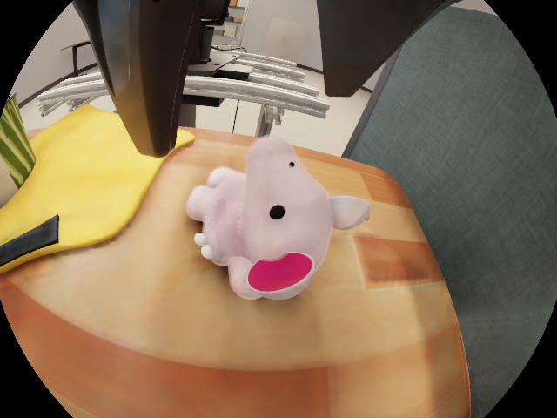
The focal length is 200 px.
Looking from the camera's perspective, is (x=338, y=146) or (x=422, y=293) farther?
(x=338, y=146)

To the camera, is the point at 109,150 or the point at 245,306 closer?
the point at 245,306

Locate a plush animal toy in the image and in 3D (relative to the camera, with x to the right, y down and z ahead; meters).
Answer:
[287, 231], at (0.002, 0.005, 0.048)

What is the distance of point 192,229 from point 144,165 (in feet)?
0.165

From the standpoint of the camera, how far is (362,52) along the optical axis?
57 mm

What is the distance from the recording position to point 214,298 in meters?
0.063

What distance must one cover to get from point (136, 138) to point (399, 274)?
11.5 centimetres

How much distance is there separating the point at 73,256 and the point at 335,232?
4.85 inches

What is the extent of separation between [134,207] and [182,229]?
2.5cm

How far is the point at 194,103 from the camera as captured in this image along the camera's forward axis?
22.2cm

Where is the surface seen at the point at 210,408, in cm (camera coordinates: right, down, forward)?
(-2.1, 6.0, 3.7)

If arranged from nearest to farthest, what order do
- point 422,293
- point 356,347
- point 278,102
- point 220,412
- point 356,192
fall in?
1. point 220,412
2. point 356,347
3. point 422,293
4. point 356,192
5. point 278,102

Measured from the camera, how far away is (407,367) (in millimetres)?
55

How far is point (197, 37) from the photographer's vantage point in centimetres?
18.9

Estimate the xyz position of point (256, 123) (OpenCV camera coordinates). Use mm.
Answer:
(-160, -617, 1357)

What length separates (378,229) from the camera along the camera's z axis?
0.350ft

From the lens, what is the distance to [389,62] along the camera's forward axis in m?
0.163

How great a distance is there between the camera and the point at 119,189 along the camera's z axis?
0.074 meters
